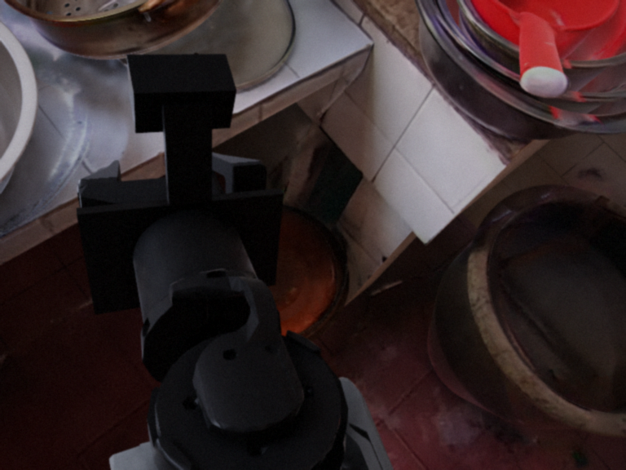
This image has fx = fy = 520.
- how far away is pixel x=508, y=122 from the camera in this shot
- Approximately 63.9 cm
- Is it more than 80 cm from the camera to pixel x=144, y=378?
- Yes
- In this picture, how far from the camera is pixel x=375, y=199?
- Approximately 102.3 cm
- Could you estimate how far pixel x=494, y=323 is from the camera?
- Approximately 95.5 cm
